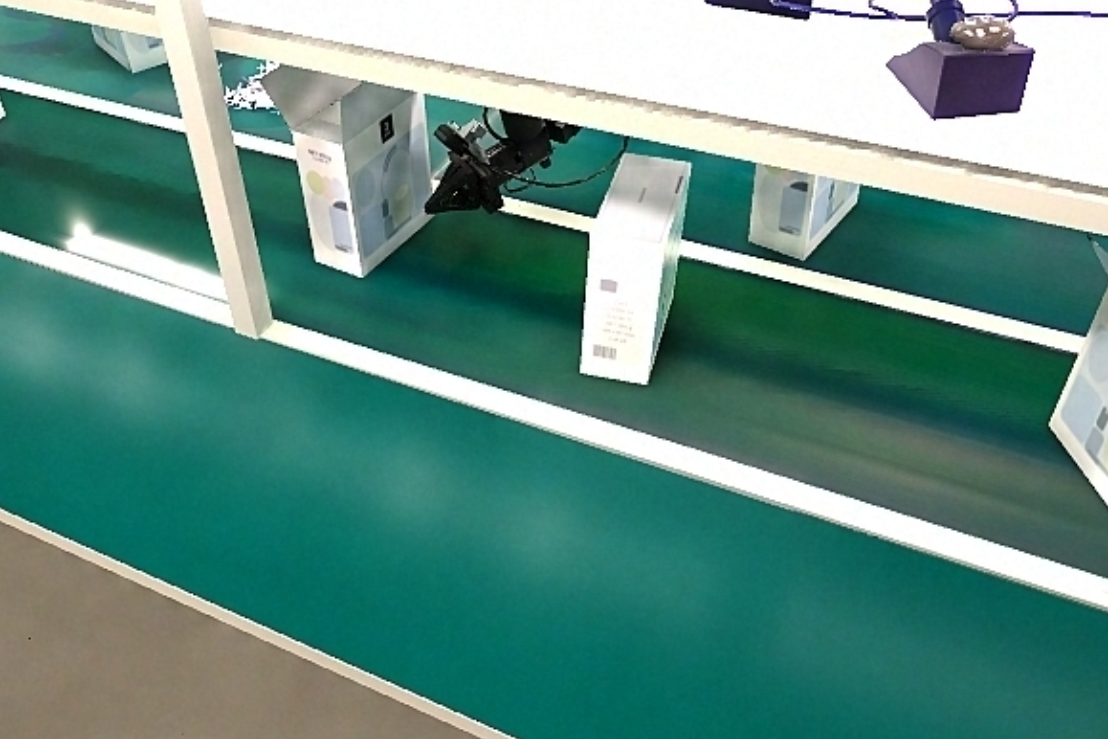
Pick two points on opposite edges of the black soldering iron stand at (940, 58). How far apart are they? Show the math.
Real span ≈ 13.1 cm
Edges: (884, 64), (1034, 50)
Span in the image = sqrt((1034 - 884)^2 + (64 - 50)^2) = 151 px
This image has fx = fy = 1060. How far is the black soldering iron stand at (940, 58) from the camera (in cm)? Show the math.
Depth = focal length * real span / span in the image = 1060 * 13.1 / 151 = 92.0 cm
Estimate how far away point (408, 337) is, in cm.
142.8
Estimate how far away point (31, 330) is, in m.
1.465
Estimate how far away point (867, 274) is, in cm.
149.0
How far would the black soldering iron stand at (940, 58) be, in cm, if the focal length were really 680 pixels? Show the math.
Depth = focal length * real span / span in the image = 680 * 13.1 / 151 = 59.0 cm
